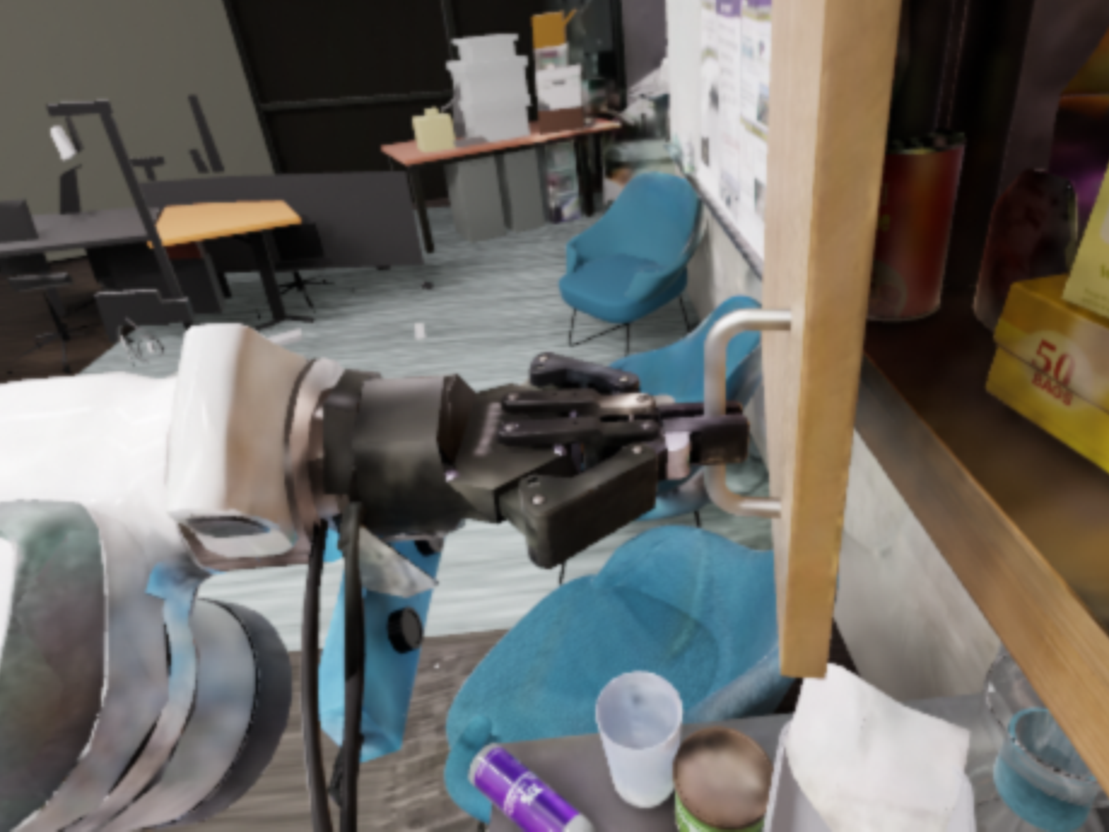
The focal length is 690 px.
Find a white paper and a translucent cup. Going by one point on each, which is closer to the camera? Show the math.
White paper: pixel (898, 760), depth ≈ 67.9 cm
Translucent cup: pixel (630, 710), depth ≈ 78.0 cm
Compare the depths: 67.9 < 78.0
Closer to the camera: white paper
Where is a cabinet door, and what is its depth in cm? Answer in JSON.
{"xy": [804, 326], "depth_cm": 22.4}
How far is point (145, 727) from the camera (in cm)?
24.8
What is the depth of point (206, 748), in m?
0.287
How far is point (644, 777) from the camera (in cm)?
71.0
